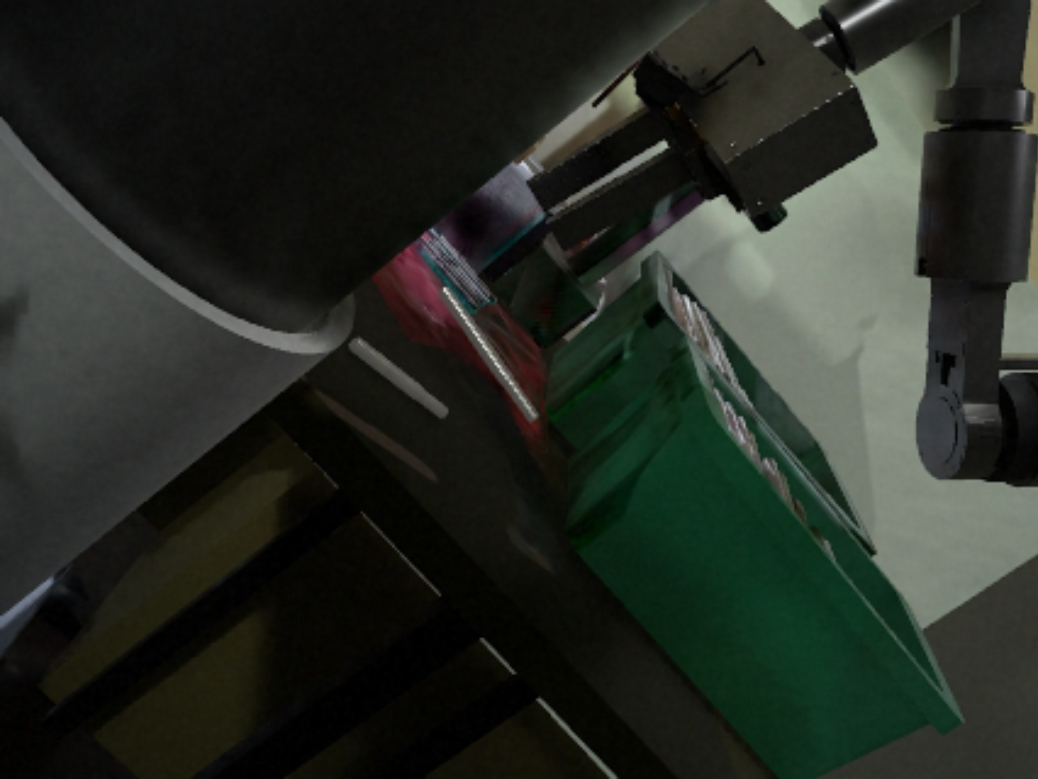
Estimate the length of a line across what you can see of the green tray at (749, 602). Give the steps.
Real size ≈ 31.2 cm
Opposite edges: (611, 418), (882, 747)
Size in the image = sqrt((882 - 611)^2 + (747 - 418)^2) = 426 px
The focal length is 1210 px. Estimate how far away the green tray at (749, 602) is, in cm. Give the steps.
Depth = focal length * real size / size in the image = 1210 * 31.2 / 426 = 88.6 cm
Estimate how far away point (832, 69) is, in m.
0.671
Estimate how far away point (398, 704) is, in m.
1.384
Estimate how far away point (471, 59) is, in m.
0.293
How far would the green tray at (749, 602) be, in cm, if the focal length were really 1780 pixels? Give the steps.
Depth = focal length * real size / size in the image = 1780 * 31.2 / 426 = 130.4 cm
